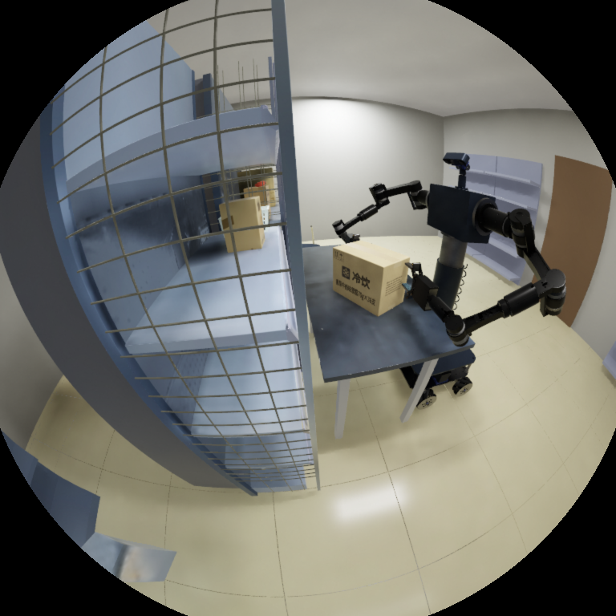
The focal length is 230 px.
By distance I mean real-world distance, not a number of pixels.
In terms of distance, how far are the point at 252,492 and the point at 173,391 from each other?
749 millimetres

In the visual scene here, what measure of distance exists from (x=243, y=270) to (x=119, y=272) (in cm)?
27.9

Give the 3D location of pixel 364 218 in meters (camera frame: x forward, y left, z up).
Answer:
(1.338, -0.358, 0.566)

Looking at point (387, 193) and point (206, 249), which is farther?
point (387, 193)

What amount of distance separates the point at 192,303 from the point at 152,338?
0.109 m

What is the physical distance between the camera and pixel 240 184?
51.35 inches

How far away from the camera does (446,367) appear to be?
1.152 metres

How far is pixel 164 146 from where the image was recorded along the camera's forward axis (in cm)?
15.6

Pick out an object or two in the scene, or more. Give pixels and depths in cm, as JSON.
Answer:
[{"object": "brown cardboard box", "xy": [361, 260], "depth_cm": 85.0}]

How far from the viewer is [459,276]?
0.978m

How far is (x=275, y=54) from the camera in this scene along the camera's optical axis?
0.118 metres

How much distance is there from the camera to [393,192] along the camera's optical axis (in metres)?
1.235

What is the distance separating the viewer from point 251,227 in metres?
0.219

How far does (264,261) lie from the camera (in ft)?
1.809

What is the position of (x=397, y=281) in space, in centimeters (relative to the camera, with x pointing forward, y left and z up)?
(86.1, -35.8, 10.8)

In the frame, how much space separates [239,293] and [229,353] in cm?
37.3

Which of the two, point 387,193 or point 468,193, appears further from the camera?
point 387,193

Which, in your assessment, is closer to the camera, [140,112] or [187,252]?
[140,112]
